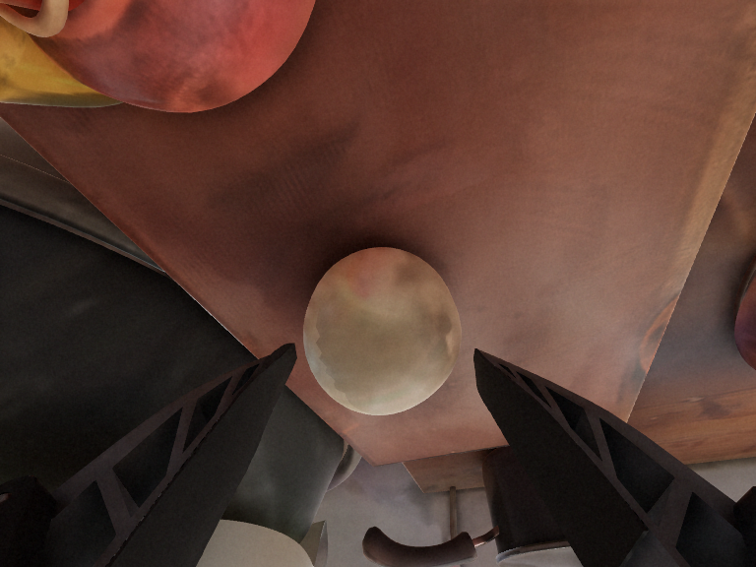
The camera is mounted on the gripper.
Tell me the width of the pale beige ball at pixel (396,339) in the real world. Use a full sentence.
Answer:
In reality, the pale beige ball at pixel (396,339) is 66 millimetres wide.
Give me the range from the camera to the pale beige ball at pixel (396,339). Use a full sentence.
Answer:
From where the picture was taken, the pale beige ball at pixel (396,339) is about 79 millimetres away.
